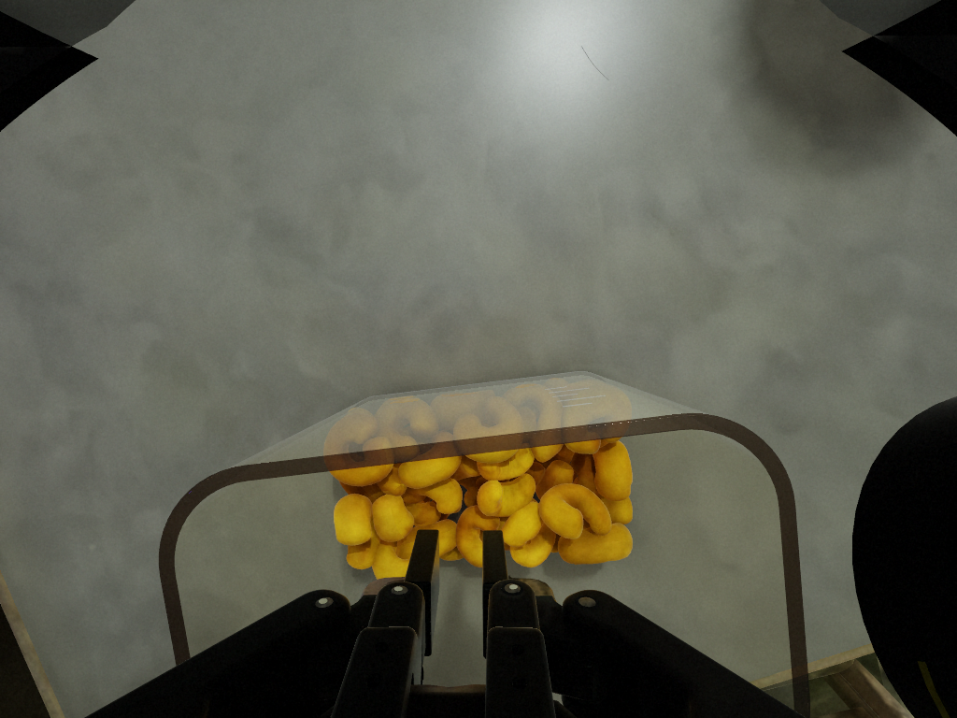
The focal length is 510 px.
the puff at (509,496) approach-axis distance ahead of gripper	6.8 cm
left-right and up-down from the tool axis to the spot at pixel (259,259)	Left: 11.1 cm, up: 11.3 cm
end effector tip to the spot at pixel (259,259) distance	19.1 cm
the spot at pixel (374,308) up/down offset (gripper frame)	Up: 8.7 cm
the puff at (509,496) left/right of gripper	Right
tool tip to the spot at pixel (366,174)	19.6 cm
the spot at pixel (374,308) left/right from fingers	Left: 5.0 cm
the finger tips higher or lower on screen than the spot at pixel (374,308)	Lower
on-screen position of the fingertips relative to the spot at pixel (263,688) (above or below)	Above
